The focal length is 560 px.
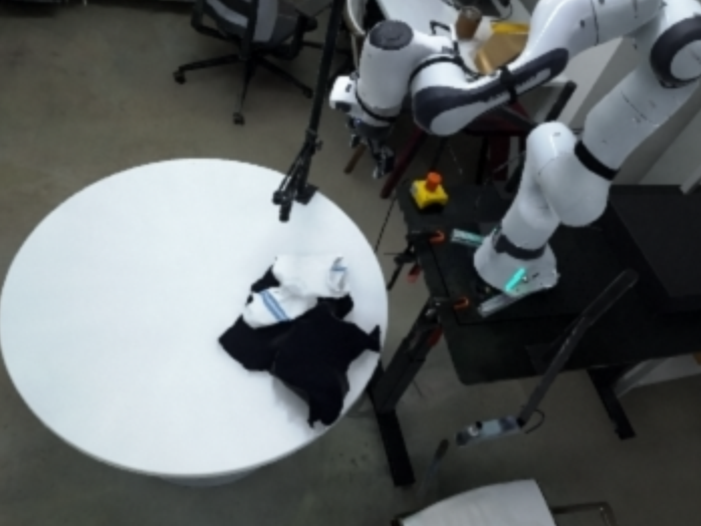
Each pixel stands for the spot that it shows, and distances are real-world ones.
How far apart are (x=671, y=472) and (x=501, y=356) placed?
1.384 m

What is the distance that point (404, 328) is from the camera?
228.6cm

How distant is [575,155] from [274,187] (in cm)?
88.7

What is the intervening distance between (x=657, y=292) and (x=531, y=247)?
454 mm

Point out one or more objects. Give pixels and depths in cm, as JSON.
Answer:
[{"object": "black cloth", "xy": [312, 338], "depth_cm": 129.1}, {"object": "white cloth", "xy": [330, 282], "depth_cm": 137.7}]

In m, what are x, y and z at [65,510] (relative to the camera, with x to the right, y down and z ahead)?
(-0.823, 0.720, 1.700)

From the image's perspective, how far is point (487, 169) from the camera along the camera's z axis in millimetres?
2980

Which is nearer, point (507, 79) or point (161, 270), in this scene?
point (507, 79)

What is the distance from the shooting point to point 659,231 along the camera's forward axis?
1532 millimetres

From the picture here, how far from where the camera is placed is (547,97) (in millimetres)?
2469

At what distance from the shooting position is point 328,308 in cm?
134.0

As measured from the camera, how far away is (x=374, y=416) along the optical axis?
2041 millimetres

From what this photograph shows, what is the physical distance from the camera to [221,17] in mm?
2554

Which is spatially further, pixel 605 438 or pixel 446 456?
pixel 605 438

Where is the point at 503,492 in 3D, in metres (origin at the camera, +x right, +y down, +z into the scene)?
(0.428, 0.635, 1.535)

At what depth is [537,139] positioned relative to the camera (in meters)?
1.145

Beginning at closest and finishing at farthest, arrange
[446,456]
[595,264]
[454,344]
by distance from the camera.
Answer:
1. [454,344]
2. [595,264]
3. [446,456]

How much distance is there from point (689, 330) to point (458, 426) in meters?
0.913
